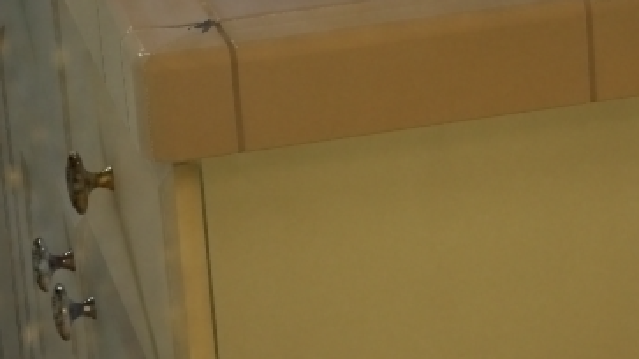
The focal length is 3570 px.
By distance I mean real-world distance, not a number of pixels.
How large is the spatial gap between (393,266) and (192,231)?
93 mm

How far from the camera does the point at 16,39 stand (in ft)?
6.927

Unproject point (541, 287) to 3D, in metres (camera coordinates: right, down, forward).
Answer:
(0.100, 0.049, 1.606)

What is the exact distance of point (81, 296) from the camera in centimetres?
195.4

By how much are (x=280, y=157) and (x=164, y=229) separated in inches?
2.44

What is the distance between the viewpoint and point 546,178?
1587 millimetres

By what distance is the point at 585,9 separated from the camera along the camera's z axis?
153.2 cm

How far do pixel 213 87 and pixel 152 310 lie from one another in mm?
177

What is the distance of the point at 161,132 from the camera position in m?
1.511

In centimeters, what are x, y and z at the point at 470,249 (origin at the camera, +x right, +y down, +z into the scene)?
(6.7, 3.1, 159.1)

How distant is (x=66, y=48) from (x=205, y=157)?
352 millimetres

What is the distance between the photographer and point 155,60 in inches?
59.12

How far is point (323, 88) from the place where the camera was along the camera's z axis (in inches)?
59.77

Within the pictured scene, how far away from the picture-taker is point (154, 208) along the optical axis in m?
1.591

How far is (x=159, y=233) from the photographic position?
5.199 ft

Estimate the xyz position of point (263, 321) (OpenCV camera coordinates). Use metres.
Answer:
(-0.025, 0.063, 1.582)
